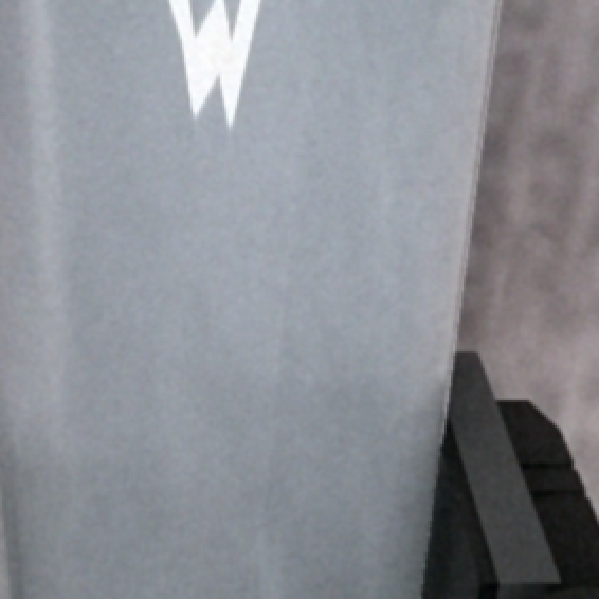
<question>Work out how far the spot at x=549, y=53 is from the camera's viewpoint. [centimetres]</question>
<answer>14 centimetres</answer>
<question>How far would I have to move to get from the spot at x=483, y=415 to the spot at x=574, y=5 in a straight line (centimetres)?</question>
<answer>4 centimetres</answer>
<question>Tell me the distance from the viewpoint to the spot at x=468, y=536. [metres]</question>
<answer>0.11 metres</answer>
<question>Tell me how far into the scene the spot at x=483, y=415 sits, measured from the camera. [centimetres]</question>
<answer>13 centimetres</answer>
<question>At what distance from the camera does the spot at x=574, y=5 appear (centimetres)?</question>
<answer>14 centimetres</answer>
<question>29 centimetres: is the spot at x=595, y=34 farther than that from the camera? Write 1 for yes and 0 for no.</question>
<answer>0</answer>
